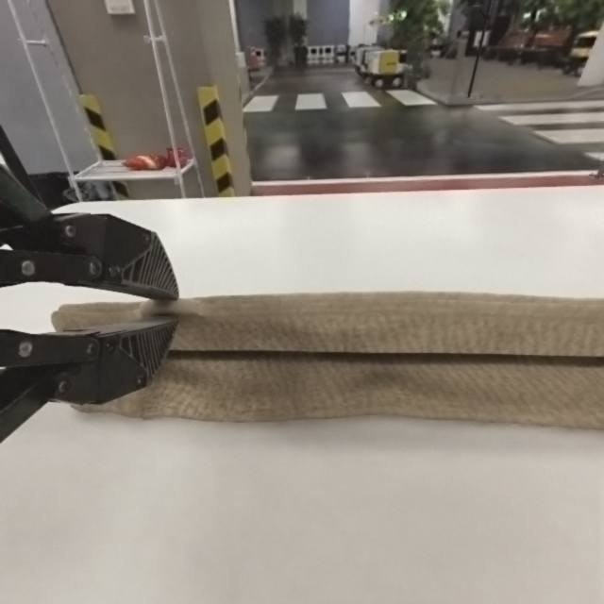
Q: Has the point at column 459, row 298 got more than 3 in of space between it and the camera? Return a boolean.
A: True
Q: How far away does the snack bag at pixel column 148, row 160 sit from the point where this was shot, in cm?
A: 175.8
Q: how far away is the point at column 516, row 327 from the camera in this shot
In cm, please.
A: 20.9
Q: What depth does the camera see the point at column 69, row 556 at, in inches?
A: 6.5
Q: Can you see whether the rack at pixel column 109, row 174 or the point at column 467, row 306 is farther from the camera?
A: rack at pixel column 109, row 174
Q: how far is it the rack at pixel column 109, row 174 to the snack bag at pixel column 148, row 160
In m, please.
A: 0.208
